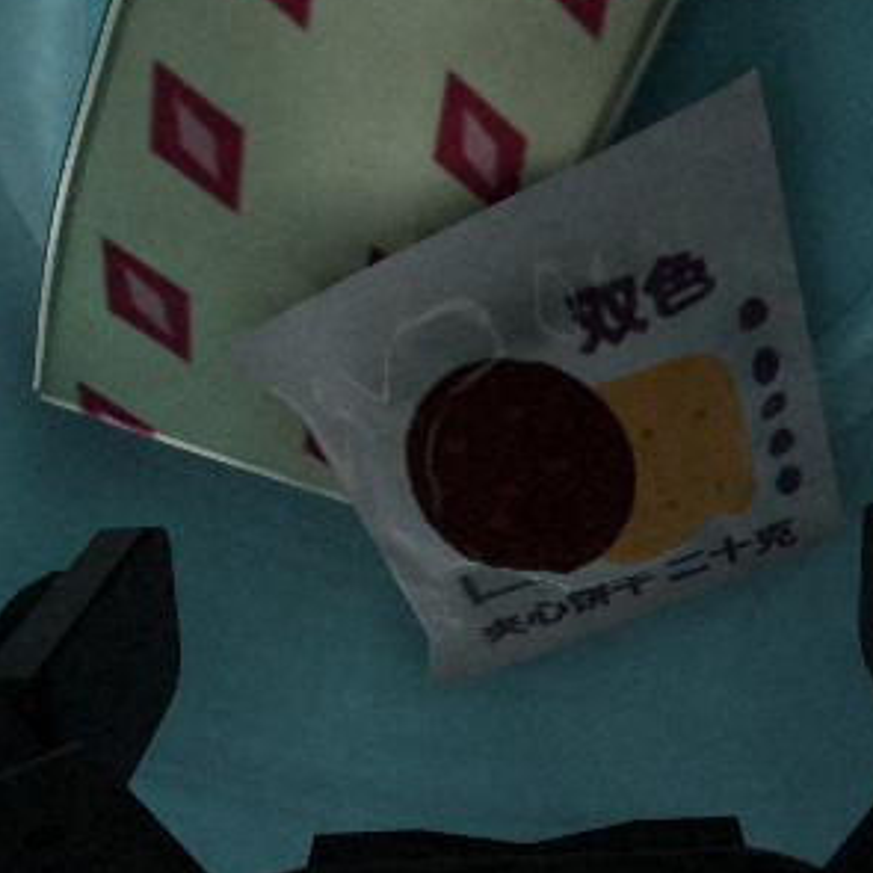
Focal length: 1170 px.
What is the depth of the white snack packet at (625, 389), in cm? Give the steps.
True size ≈ 7.9 cm
Endpoints: (364, 524), (801, 299)
Size in the image = sqrt((801 - 364)^2 + (524 - 299)^2) = 492 px
Distance from the camera = focal length * true size / size in the image = 1170 * 7.9 / 492 = 18.8 cm
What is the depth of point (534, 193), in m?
0.16
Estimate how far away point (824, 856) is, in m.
0.19
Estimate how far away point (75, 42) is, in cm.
18.4
